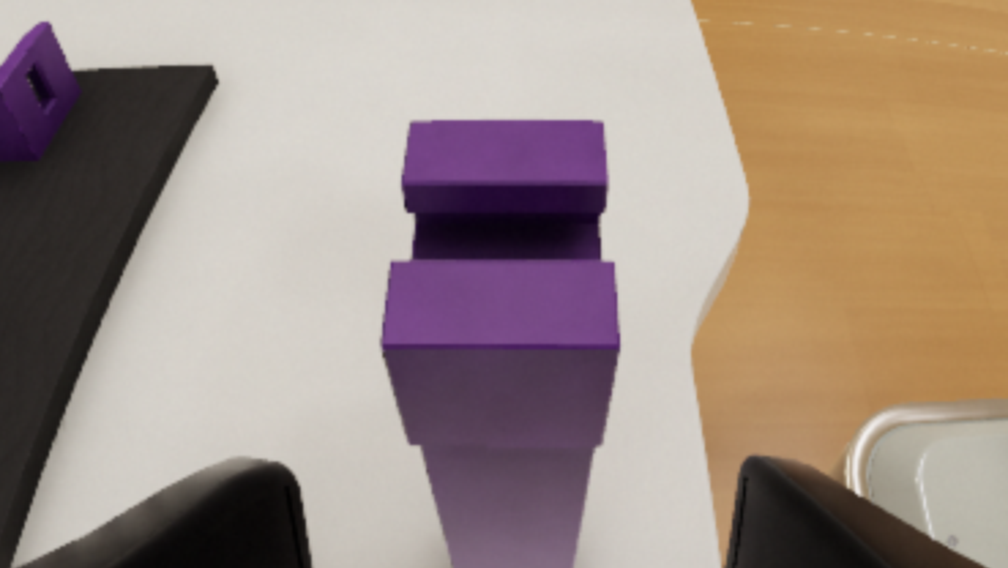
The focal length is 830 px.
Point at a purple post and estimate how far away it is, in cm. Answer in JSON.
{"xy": [501, 233], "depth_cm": 8.7}
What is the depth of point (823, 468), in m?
0.978
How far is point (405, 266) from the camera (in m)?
0.072
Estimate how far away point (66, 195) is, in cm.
21.0
